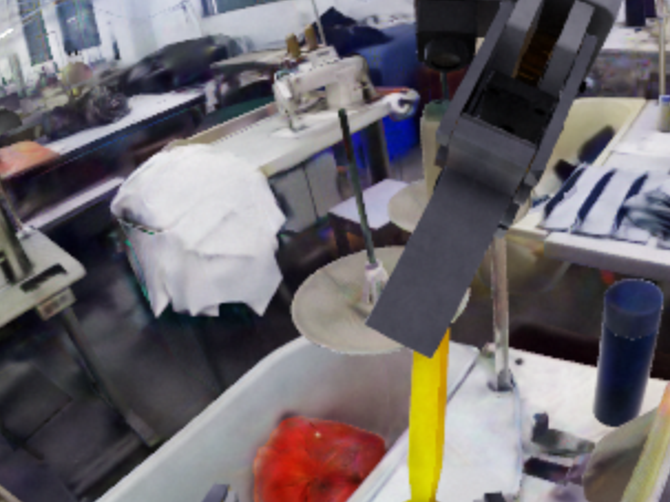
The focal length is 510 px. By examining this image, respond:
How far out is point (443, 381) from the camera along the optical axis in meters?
0.160

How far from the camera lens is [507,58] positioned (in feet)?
0.486

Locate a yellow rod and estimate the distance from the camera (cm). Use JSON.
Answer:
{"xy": [434, 377], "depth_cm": 15.9}

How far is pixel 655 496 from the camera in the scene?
0.770 feet

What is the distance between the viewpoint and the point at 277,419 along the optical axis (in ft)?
2.846

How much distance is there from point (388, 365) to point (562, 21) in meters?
0.767

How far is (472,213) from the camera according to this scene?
15.6 centimetres

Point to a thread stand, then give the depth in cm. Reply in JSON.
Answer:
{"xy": [321, 317], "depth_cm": 36.2}

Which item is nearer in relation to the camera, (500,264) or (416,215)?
(416,215)

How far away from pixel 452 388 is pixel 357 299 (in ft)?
1.275

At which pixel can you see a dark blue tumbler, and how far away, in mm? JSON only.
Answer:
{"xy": [626, 381], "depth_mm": 508}

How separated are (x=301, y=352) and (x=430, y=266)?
30.13 inches

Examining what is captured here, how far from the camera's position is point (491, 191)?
0.510 ft

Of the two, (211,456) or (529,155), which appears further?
(211,456)

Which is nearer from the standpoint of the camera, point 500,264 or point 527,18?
point 527,18

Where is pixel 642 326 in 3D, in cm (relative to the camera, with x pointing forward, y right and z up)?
(46.3, 31.3, -9.0)

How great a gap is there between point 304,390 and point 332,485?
185mm

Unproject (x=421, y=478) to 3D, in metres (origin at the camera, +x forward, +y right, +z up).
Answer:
(0.154, 0.026, -0.074)

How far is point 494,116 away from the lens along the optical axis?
173mm

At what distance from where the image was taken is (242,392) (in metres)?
0.829
